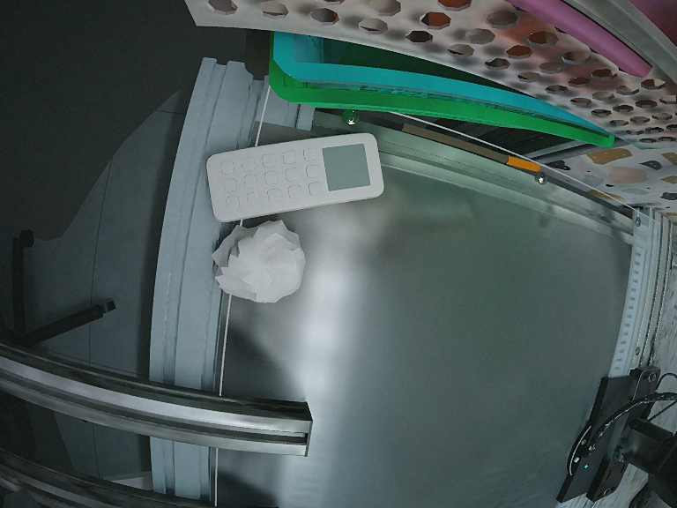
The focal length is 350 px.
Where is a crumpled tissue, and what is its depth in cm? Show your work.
Location: (261, 263)
Endpoints: (217, 269), (304, 256)
Size in pixels = √((304 − 217)² + (269 − 256)²) = 88 px
Physical size ≈ 5.5 cm
Depth = focal length × physical size ÷ size in pixels = 350 × 5.5 ÷ 88 = 21.9 cm
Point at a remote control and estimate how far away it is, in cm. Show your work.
Location: (240, 195)
Endpoints: (209, 189), (379, 161)
Size in pixels = √((379 − 209)² + (189 − 161)²) = 172 px
Physical size ≈ 11.0 cm
Depth = focal length × physical size ÷ size in pixels = 350 × 11.0 ÷ 172 = 22.4 cm
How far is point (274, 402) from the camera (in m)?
0.232
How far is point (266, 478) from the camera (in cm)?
24.0
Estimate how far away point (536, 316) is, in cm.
28.8
